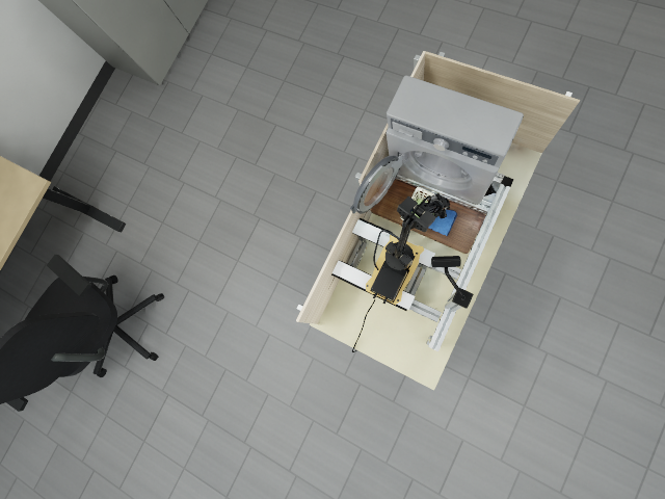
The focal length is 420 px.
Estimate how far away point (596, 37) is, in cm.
252.7
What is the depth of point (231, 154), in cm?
282.7
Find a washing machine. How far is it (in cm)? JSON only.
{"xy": [478, 124], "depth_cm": 121.0}
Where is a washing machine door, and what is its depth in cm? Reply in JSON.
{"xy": [370, 189], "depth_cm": 144.0}
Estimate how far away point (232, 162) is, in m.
2.814
